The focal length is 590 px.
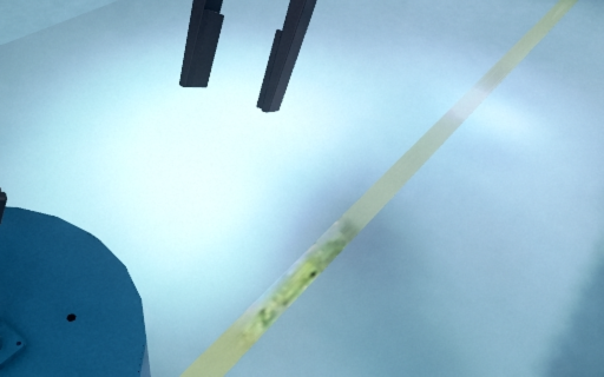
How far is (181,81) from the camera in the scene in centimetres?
30.7

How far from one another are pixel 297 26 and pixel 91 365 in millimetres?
656

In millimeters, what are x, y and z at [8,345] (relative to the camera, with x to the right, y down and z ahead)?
(-392, 211, 783)

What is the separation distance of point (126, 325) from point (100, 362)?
0.208ft

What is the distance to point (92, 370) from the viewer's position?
30.88 inches

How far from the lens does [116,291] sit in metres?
0.88

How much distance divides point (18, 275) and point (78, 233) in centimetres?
11.1

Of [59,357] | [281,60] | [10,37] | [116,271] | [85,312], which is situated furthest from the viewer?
[10,37]

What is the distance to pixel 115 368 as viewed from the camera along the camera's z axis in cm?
79.1

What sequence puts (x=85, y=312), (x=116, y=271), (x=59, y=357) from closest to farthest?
1. (x=59, y=357)
2. (x=85, y=312)
3. (x=116, y=271)

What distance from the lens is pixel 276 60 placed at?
0.968 ft

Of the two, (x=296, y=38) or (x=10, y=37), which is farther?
(x=10, y=37)

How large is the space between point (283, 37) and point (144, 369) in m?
0.66

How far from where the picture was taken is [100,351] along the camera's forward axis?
805mm

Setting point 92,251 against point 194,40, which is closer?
point 194,40

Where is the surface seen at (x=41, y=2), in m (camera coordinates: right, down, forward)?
(-0.896, -0.640, 2.016)

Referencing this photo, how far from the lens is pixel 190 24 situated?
301mm

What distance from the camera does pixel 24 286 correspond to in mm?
866

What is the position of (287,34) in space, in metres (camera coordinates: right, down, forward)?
(-0.007, -0.077, 0.292)

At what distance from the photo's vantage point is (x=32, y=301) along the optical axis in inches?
33.47

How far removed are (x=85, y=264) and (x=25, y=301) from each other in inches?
3.91

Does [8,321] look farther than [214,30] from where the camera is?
Yes

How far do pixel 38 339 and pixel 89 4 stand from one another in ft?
5.11
